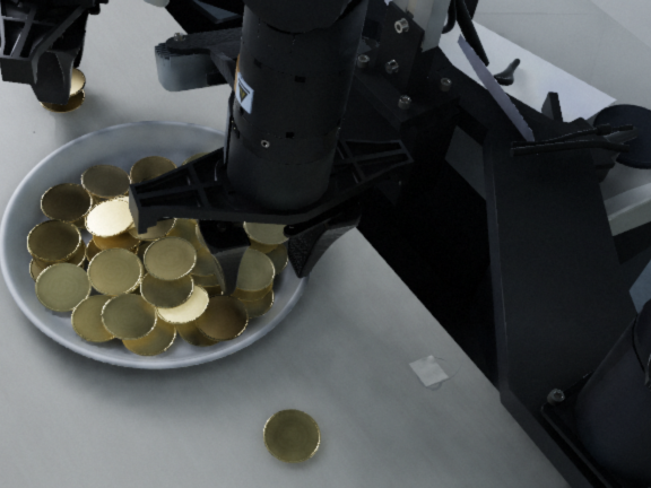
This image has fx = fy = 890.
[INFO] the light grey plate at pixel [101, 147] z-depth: 62.0 cm
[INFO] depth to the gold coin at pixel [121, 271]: 55.9 cm
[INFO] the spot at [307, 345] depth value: 55.7 cm
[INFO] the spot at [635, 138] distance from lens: 74.2 cm
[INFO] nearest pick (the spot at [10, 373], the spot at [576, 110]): The spot at [10, 373]
